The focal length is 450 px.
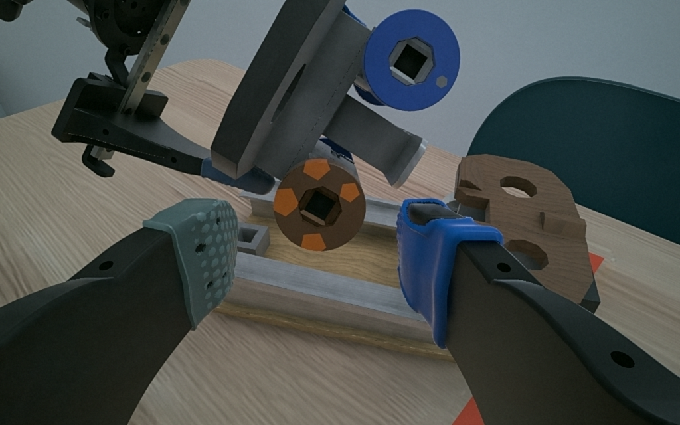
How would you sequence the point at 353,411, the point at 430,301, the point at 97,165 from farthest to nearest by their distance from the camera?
the point at 353,411
the point at 97,165
the point at 430,301

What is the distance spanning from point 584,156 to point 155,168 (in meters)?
0.47

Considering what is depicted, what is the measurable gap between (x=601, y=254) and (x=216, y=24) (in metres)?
1.07

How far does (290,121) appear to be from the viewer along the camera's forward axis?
0.18 meters

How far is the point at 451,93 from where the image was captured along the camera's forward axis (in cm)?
121.7

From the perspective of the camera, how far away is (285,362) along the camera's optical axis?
0.30m

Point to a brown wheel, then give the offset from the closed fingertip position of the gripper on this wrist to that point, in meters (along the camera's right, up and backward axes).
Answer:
[328,196], offset (0.002, 0.007, -0.034)

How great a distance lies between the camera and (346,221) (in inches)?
6.33

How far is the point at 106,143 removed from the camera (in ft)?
0.67

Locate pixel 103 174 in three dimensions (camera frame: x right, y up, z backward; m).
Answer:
(-0.118, 0.019, -0.222)

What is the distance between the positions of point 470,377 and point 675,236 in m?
0.49

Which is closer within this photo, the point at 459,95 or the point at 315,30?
the point at 315,30

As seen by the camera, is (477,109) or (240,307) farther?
(477,109)

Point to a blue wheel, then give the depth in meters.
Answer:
(410, 54), 0.155 meters

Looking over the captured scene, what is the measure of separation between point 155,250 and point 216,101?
1.833 ft

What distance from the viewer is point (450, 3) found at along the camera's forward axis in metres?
1.08

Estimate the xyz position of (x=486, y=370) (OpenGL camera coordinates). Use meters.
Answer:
(0.029, -0.031, -0.087)

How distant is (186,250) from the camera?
102 mm

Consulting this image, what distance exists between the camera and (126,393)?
0.295 feet
